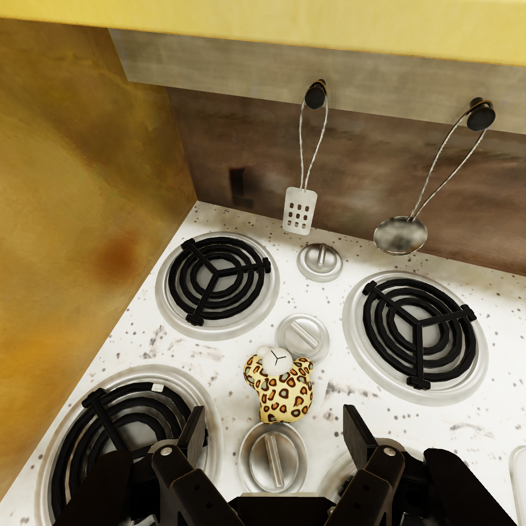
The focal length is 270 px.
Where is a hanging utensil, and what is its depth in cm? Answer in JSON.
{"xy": [393, 230], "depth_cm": 23.4}
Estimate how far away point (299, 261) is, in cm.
30.1
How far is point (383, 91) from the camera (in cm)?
16.2
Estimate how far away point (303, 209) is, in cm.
24.0
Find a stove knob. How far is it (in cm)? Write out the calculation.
Pixel: (321, 266)
Edges: (296, 263), (343, 263)
Apparent span = 343 - 296 = 47 px
Actual span ≈ 5.2 cm
Distance = focal length × actual span / apparent span = 270 × 5.2 / 47 = 29.9 cm
